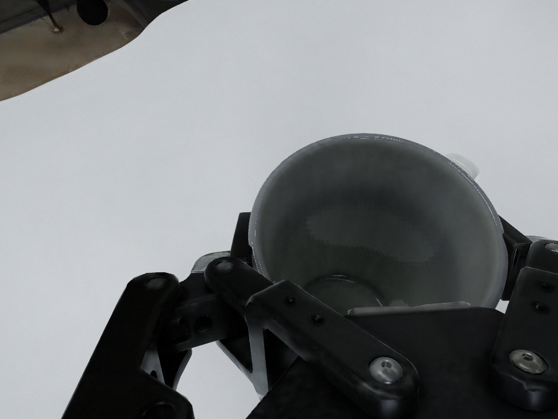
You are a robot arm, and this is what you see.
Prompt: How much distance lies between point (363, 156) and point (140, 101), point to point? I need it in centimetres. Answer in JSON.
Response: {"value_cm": 29.5}

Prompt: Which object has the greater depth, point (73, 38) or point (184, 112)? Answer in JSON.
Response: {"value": "point (73, 38)"}

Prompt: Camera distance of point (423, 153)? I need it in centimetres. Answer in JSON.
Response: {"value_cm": 14.8}

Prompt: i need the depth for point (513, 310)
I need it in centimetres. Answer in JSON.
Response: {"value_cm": 8.3}

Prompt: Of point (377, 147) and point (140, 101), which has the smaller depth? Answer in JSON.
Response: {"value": "point (377, 147)"}

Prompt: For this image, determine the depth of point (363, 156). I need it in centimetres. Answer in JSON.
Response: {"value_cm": 15.8}

